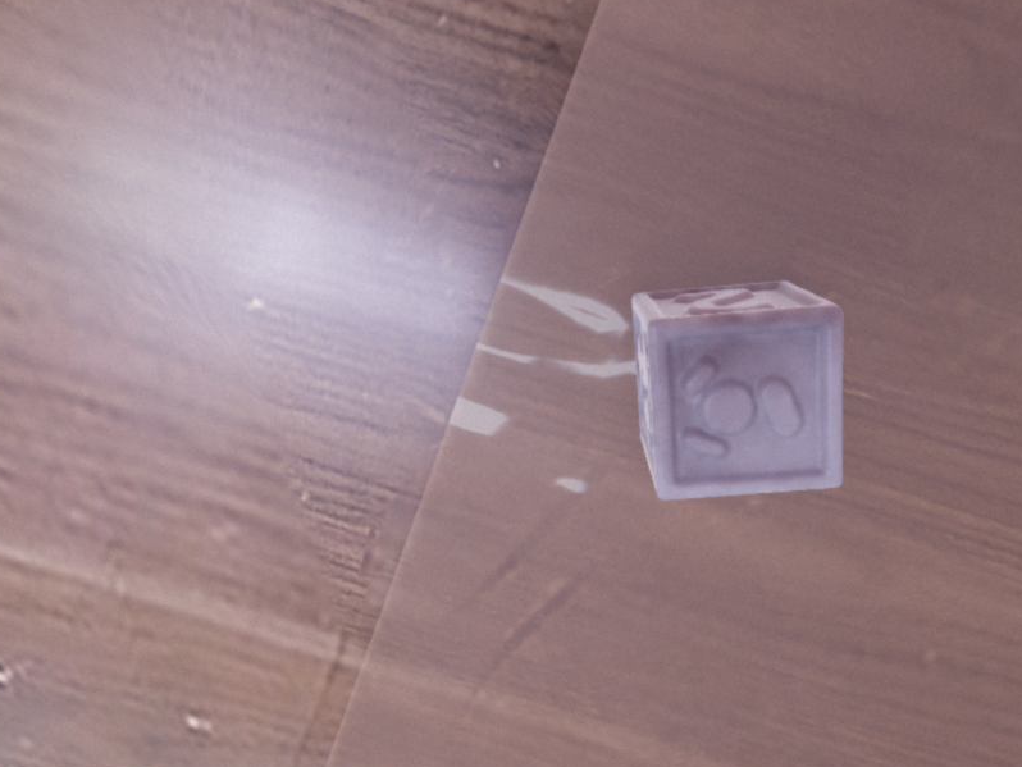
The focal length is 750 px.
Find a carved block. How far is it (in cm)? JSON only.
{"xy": [748, 359], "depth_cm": 20.2}
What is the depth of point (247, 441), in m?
0.267
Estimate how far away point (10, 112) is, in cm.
24.2
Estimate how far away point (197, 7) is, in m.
0.234
